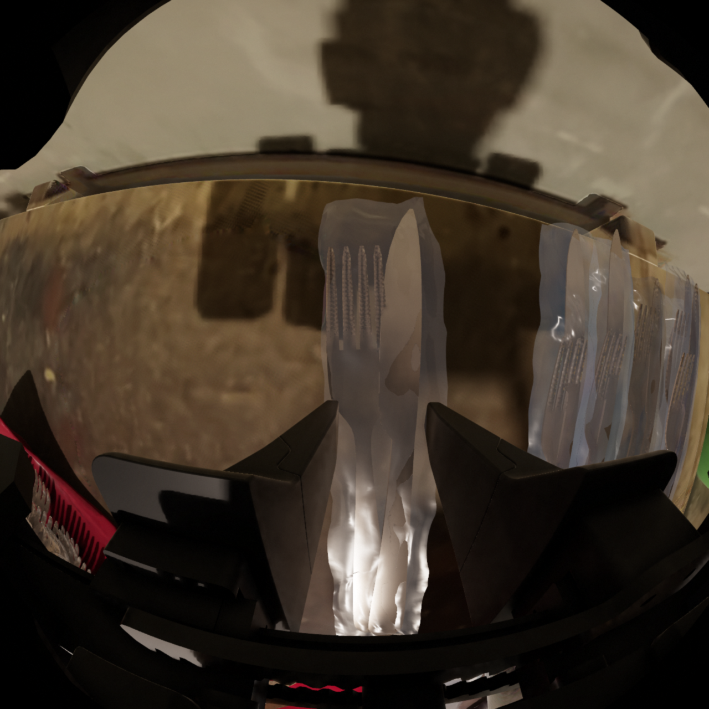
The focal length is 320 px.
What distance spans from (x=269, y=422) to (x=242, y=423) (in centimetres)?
1.3

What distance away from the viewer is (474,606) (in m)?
0.06

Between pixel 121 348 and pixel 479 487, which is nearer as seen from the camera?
pixel 479 487

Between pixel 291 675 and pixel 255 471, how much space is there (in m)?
0.04

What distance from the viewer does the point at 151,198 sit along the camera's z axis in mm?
145

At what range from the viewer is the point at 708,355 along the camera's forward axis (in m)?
0.15

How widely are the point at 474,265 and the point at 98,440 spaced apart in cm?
23.2

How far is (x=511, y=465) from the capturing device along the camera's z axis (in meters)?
0.06

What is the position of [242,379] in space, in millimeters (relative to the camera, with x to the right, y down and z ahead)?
(-52, 12, 145)

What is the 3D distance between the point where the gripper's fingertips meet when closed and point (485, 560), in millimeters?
62

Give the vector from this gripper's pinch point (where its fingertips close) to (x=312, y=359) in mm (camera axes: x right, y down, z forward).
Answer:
(-27, -19, 34)

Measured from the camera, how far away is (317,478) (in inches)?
2.86

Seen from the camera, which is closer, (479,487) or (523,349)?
(479,487)

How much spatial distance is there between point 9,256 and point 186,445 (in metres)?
0.23

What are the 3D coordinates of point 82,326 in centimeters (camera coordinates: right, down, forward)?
(-16.3, -1.7, 14.5)

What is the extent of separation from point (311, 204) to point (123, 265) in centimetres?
11.1

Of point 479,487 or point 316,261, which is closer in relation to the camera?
point 479,487

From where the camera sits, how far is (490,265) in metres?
0.14

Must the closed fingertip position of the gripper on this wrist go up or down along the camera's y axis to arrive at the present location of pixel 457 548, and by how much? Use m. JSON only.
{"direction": "down", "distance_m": 0.032}

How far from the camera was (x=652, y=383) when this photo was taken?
0.14 m

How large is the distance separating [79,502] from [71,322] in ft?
0.38

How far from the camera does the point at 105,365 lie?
145 millimetres

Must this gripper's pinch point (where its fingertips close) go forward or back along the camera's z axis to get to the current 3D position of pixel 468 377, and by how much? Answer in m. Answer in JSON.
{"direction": "forward", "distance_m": 0.034}

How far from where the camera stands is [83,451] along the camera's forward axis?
0.476 ft

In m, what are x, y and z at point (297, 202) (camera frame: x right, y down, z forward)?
(-0.028, -0.075, 0.145)
